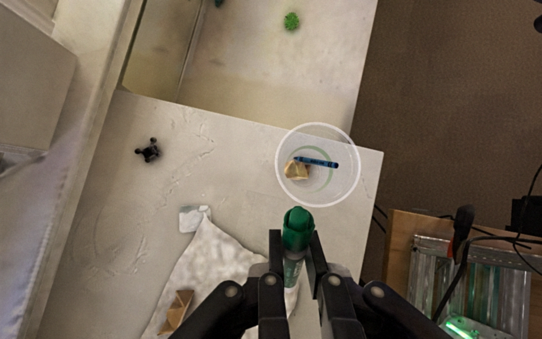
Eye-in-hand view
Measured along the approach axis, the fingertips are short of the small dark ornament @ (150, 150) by 206 millimeters.
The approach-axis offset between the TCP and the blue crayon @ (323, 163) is 158 millimeters.
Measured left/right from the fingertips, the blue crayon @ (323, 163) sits 55 millimeters right.
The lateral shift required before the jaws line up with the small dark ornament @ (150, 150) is 198 millimeters left.
